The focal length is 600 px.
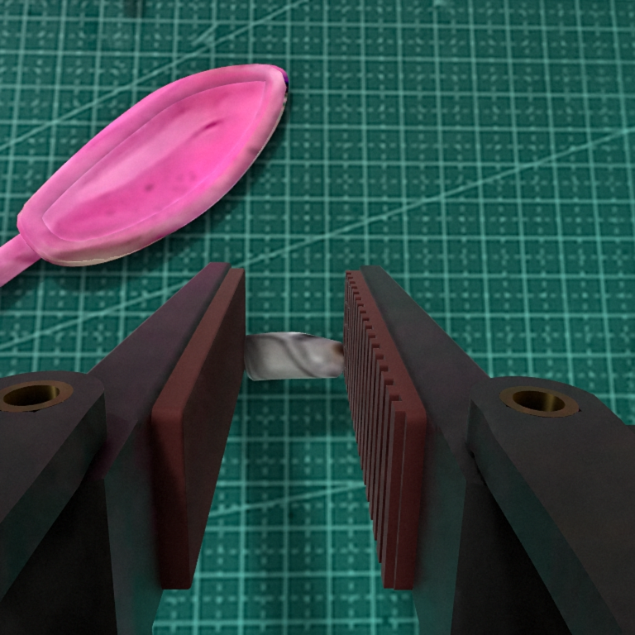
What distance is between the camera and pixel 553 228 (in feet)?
0.504

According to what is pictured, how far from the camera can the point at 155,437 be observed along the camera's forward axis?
58 millimetres

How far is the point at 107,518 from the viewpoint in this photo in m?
0.045

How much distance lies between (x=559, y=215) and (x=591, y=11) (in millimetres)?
61

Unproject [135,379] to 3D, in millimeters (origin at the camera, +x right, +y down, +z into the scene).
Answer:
(-19, 6, 63)

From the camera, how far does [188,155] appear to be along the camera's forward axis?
14.8cm

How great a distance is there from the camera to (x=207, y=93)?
0.492 ft

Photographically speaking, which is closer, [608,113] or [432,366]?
[432,366]

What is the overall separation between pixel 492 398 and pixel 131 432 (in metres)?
0.030

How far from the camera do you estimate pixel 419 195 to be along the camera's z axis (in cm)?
15.4

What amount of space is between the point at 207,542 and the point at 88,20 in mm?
138

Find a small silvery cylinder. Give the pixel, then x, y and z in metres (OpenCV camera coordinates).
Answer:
(317,358), at (0.000, 0.009, 0.125)

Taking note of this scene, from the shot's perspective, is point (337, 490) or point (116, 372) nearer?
point (116, 372)

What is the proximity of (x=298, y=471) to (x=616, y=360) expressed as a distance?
83 mm

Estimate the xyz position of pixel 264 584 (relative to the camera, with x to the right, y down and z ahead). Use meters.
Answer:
(-0.012, 0.061, 0.136)

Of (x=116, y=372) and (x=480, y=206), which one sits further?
(x=480, y=206)

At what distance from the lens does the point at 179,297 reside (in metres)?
0.096

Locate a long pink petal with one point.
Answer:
(135, 202)

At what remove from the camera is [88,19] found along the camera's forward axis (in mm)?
160
